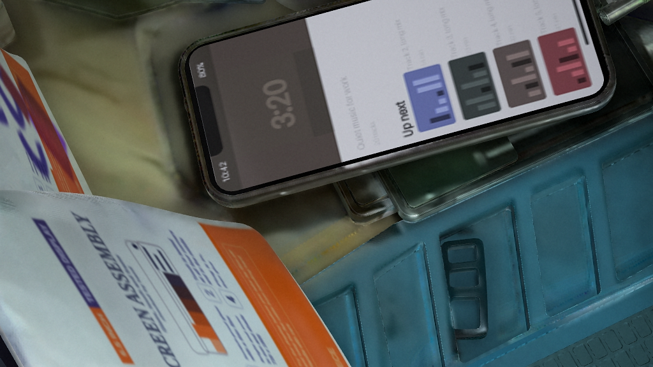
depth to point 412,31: 0.723 metres.
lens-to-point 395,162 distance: 0.709 metres.
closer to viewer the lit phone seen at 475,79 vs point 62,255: Point 62,255.
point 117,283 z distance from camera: 0.593 metres.
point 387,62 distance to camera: 0.720 metres.
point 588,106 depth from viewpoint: 0.704 metres.
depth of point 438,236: 0.708 metres.
